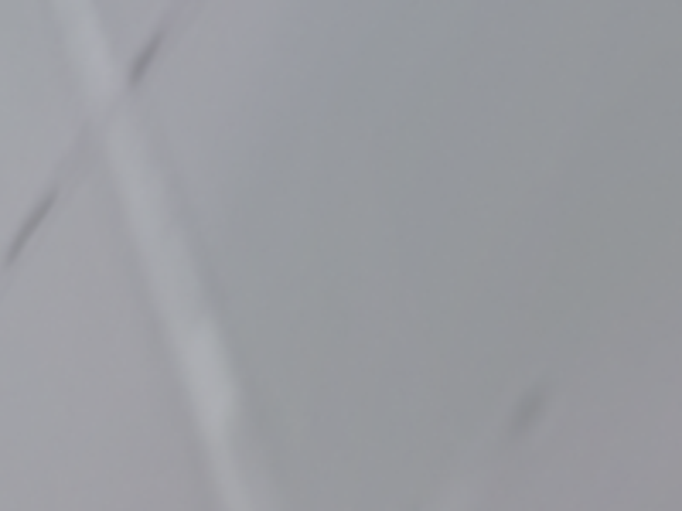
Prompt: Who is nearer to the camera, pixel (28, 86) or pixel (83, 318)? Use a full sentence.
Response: Comparing pixel (28, 86) and pixel (83, 318), the smaller distance from the camera belongs to pixel (83, 318).

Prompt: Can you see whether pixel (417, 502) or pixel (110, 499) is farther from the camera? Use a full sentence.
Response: Out of pixel (417, 502) and pixel (110, 499), the one further from the camera is pixel (110, 499).

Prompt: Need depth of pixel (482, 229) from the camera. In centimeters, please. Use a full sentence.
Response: Pixel (482, 229) lies at roughly 19.1 centimetres from the camera.

